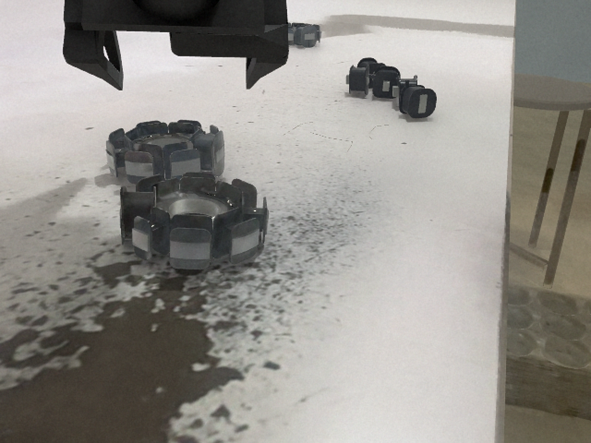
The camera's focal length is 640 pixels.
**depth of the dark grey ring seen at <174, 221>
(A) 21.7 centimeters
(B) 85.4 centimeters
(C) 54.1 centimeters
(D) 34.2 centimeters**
(D) 34.2 centimeters

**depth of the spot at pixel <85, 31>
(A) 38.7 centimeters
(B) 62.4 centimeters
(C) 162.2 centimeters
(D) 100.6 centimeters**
(A) 38.7 centimeters

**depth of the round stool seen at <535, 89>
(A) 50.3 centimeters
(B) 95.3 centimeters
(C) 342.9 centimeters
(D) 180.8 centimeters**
(D) 180.8 centimeters

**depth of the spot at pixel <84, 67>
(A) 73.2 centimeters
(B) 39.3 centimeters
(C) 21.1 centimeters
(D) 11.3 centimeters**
(B) 39.3 centimeters

